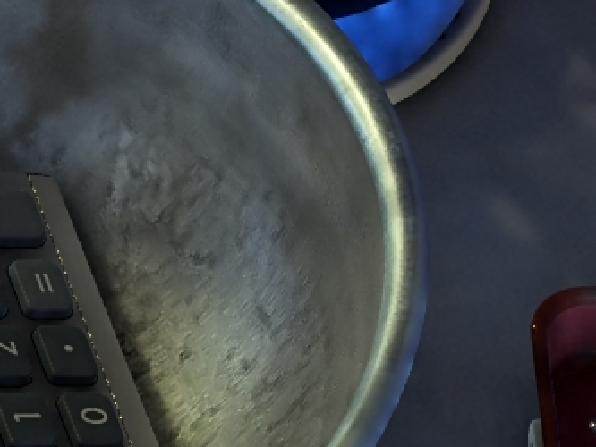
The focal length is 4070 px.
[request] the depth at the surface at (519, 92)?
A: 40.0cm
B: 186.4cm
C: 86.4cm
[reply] C
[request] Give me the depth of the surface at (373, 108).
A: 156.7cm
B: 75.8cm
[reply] B
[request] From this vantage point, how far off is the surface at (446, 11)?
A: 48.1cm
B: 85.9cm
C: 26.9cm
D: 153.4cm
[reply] B
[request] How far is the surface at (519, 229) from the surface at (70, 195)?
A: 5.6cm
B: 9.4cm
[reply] B
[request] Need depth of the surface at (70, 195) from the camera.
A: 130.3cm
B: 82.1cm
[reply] B
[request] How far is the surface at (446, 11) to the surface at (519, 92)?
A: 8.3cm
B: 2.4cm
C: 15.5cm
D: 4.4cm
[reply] B
